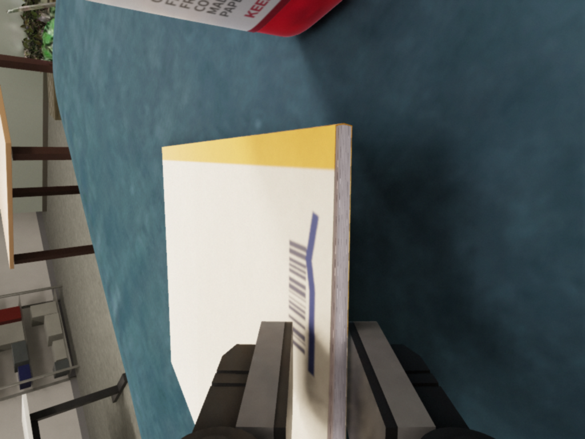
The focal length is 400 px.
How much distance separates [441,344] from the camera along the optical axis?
115 millimetres

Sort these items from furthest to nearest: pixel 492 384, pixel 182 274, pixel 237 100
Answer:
pixel 182 274
pixel 237 100
pixel 492 384

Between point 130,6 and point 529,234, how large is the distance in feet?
0.385

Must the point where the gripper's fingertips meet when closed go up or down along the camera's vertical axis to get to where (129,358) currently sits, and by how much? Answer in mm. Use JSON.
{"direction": "down", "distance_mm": 97}

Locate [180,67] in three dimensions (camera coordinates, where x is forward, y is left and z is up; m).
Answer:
(0.232, 0.064, 0.087)

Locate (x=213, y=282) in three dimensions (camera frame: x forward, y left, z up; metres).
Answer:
(0.161, 0.031, -0.025)

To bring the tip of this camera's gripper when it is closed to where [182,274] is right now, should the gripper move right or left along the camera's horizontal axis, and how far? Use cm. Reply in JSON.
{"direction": "left", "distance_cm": 6.6}

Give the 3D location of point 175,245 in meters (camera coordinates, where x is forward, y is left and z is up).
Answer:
(0.236, 0.069, -0.015)

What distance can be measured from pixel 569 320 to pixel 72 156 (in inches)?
20.98

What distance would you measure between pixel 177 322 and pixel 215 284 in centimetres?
10.4

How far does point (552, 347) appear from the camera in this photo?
3.65 inches

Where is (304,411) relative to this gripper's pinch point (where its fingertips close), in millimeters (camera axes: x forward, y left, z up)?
(9, 3, -11)

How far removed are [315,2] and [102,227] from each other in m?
0.361

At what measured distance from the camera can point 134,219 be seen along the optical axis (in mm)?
328

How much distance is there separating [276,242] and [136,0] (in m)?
0.074

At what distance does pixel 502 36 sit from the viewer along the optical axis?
0.094 metres

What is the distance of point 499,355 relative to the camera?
103 mm

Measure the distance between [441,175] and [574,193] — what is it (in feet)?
0.104

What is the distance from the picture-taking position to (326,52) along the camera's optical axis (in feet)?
0.458

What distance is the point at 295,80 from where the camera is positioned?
0.506 ft

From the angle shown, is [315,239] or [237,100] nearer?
[315,239]

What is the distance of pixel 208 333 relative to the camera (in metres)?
0.174

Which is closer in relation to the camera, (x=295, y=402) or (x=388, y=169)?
(x=295, y=402)

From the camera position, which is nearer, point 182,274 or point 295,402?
point 295,402

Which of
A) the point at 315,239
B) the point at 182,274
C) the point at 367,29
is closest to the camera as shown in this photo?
the point at 315,239

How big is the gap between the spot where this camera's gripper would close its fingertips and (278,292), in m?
0.025

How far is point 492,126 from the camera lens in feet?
0.322
